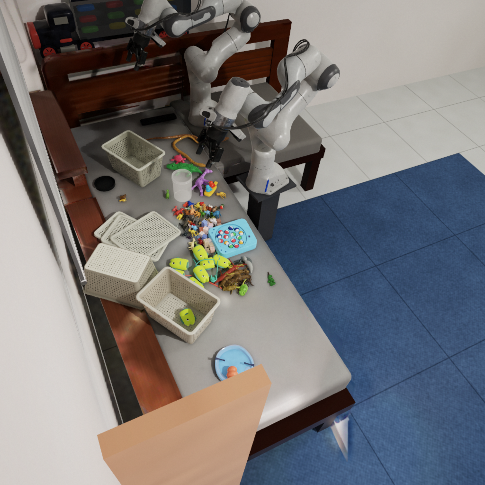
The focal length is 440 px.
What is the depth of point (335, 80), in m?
1.80
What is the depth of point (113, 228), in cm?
190.1
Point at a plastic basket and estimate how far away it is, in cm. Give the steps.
Location: (124, 166)
Edge pixels: (109, 140), (160, 174)
Apparent span = √((160 − 109)² + (174 − 140)²) = 61 px
Real span ≈ 28.6 cm
Depth = focal length × real span / apparent span = 440 × 28.6 / 61 = 206.3 cm
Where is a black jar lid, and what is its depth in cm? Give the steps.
Location: (107, 186)
Edge pixels: (94, 183), (115, 183)
Apparent span = 115 − 94 = 21 px
Real span ≈ 10.5 cm
Depth = focal length × real span / apparent span = 440 × 10.5 / 21 = 220.0 cm
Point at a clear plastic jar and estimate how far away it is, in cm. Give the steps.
Location: (183, 194)
Edge pixels: (181, 168), (181, 202)
Apparent span = 202 − 168 = 34 px
Real span ≈ 15.8 cm
Depth = focal length × real span / apparent span = 440 × 15.8 / 34 = 204.5 cm
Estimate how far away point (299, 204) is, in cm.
273.6
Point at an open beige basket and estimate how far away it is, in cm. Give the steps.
Location: (167, 282)
Edge pixels: (148, 282), (208, 324)
Apparent span = √((208 − 148)² + (324 − 282)²) = 73 px
Real span ≈ 27.2 cm
Depth = focal length × real span / apparent span = 440 × 27.2 / 73 = 163.9 cm
